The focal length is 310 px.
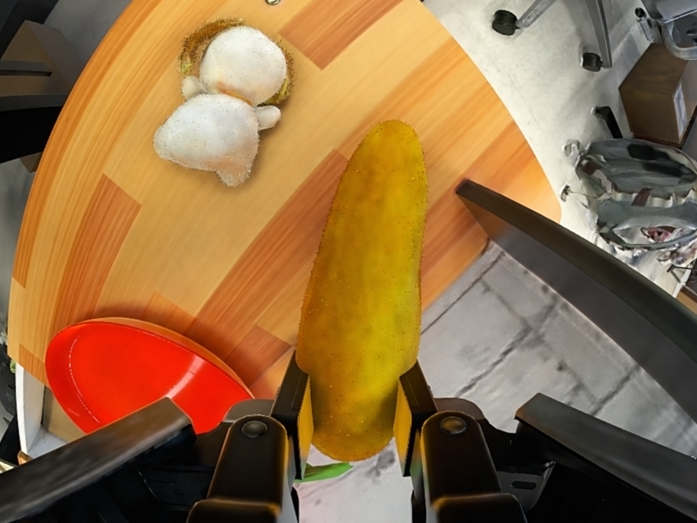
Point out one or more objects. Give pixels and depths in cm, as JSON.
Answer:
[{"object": "white plush toy", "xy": [226, 116], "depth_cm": 9.4}, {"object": "toy carrot", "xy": [366, 293], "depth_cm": 7.0}]

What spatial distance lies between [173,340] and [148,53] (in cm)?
15.0

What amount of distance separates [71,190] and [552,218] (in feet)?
0.996

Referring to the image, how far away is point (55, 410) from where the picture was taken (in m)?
0.285

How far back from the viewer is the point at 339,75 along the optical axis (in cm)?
12.7

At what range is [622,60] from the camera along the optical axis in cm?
67.0

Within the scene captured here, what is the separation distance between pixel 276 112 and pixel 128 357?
0.181m

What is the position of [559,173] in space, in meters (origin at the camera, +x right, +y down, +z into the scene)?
(0.696, -0.289, 0.826)

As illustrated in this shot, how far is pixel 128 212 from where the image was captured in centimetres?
13.3

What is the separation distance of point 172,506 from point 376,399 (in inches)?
2.24

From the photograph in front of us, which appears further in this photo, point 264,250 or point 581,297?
point 264,250

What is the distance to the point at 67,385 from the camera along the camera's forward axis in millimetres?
163

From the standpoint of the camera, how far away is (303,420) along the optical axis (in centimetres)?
6.6

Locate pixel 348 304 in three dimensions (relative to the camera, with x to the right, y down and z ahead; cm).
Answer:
(0.0, 1.0, 7.1)

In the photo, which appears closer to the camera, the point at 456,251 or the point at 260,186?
the point at 260,186

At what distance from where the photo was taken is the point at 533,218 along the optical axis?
0.364 ft

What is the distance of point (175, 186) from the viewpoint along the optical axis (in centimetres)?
13.4

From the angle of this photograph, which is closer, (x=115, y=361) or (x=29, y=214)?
(x=29, y=214)
